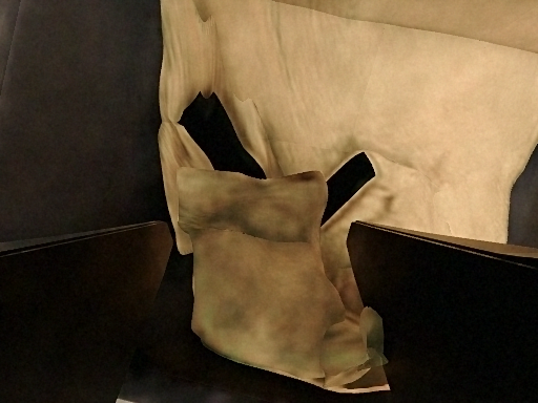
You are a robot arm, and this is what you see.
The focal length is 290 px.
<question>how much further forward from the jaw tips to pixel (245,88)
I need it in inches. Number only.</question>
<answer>2.5</answer>
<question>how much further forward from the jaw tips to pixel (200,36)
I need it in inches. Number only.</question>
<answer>2.4</answer>
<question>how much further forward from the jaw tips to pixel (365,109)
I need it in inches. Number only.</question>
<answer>2.3</answer>
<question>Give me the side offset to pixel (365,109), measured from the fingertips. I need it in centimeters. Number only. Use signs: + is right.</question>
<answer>4.8</answer>
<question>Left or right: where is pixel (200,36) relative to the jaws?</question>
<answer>left</answer>
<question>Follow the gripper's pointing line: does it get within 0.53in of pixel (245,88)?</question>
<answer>No</answer>
